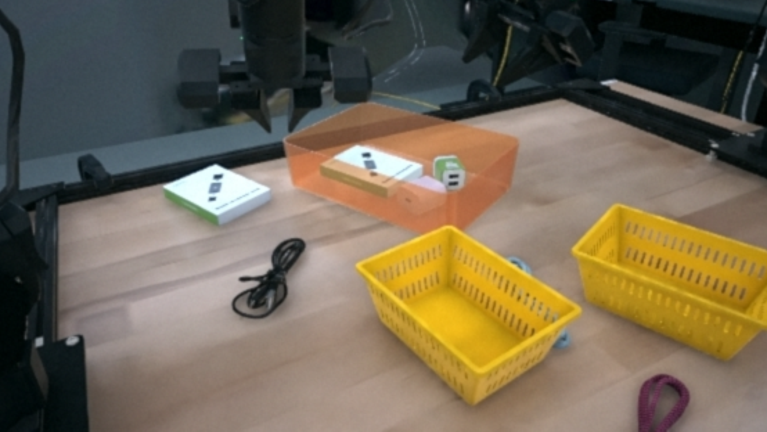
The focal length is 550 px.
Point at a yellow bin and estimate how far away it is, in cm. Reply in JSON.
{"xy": [428, 328], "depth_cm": 40.0}
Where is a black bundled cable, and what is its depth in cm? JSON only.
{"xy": [278, 269], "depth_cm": 54.7}
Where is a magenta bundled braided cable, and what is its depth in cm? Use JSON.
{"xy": [677, 413], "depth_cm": 39.1}
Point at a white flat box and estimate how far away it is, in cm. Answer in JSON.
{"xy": [195, 194], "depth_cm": 67.6}
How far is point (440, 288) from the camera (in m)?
0.53
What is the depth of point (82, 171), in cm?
72.7
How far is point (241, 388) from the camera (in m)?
0.43
